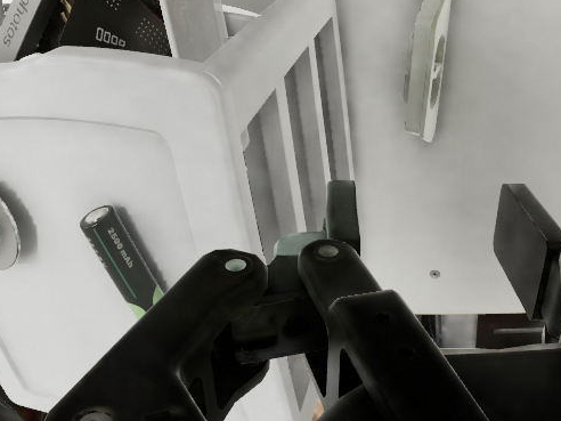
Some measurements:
Prompt: Which lies at a shorter distance from the camera: the spot at pixel <309, 364> or the battery near <103, 221>? Reply in plain English.
Response: It looks like the spot at pixel <309, 364> is nearer.

Prompt: For the log: distance between the spot at pixel <206, 73> and the battery near <103, 221>? Reply in plain English.
Response: About 66 mm, straight-line.

Prompt: How far from the camera would you say the spot at pixel <91, 402> is? Reply in plain English.
Response: About 82 mm from the camera.

Prompt: how far away is the spot at pixel <526, 81> from the spot at pixel <91, 402>
Reply in plain English.
Response: roughly 307 mm

